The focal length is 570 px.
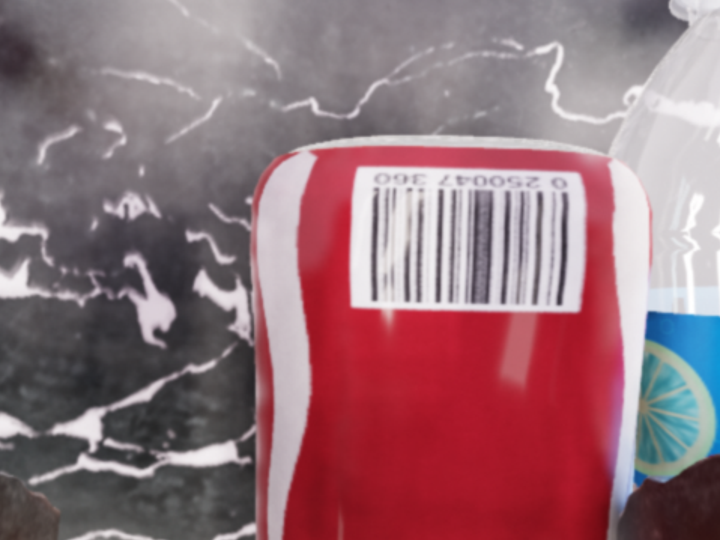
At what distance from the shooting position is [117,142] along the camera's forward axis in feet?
0.475

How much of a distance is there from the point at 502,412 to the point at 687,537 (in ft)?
0.085

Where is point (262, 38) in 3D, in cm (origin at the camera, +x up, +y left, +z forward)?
(5.8, 2.4, 14.3)

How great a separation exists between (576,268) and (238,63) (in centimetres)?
10.3

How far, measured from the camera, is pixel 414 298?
0.078 metres

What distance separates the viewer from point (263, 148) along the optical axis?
0.144 m

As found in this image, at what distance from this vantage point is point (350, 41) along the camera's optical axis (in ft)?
0.469

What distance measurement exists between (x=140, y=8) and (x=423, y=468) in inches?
5.06

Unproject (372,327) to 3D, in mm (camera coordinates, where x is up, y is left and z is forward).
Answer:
(-8, -2, 79)

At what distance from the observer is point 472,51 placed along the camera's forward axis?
0.468ft

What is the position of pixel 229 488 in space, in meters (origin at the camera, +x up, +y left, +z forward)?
(-0.056, 0.033, 0.148)

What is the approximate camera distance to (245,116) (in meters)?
0.144

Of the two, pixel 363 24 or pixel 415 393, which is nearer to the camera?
pixel 415 393

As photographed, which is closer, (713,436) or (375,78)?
(713,436)

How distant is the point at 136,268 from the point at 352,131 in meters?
0.065

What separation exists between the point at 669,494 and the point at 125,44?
14.8cm

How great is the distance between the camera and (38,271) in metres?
0.147

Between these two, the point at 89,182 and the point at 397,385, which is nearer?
the point at 397,385

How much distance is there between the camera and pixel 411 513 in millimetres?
81

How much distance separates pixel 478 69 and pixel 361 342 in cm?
9.2

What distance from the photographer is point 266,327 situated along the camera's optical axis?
8.8cm
